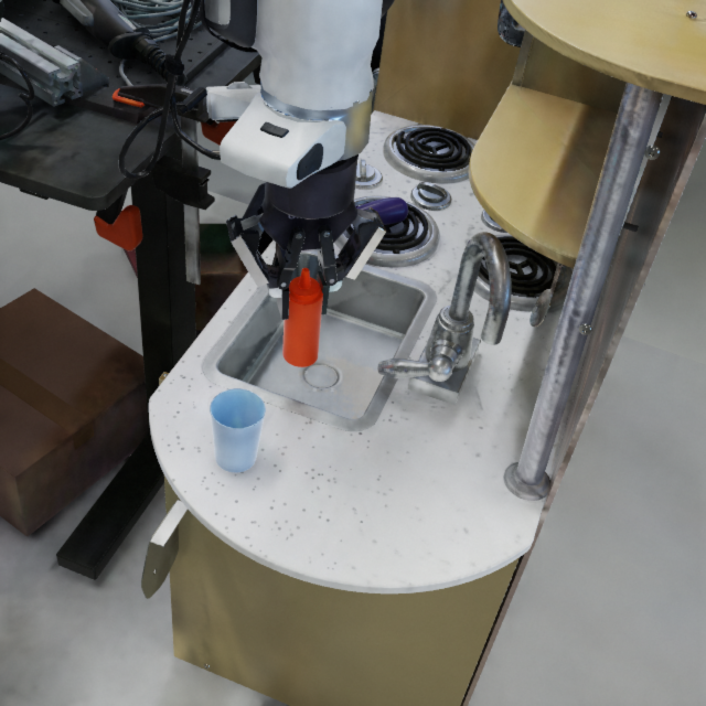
In the comparison between the spot at <139, 383> and the faucet handle @ <436, 368>, the closer to the camera is the faucet handle @ <436, 368>.
Seen from the camera, the blue cup @ <242, 424> lies at a depth of 0.86 m.
The spot at <483, 91> has a depth from the camera of 1.29 m.
